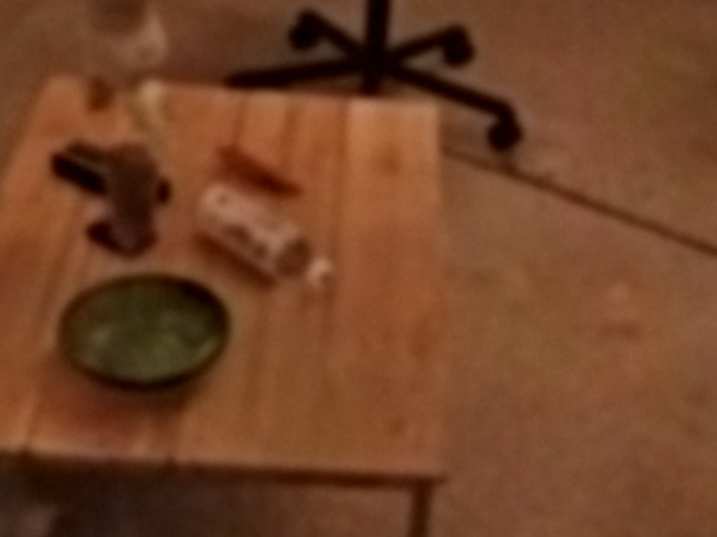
Q1. What is the width of the dark green bowl at (187, 328), in feet? Leave out the unit.
A1. 0.6

Q2. What's the range from the camera to the cup at (124, 161), in feet? Leave out the unit.
A2. 5.2

Q3. distance camera the bottle at (281, 242)
In feet, please. Leave out the unit.
A3. 5.1

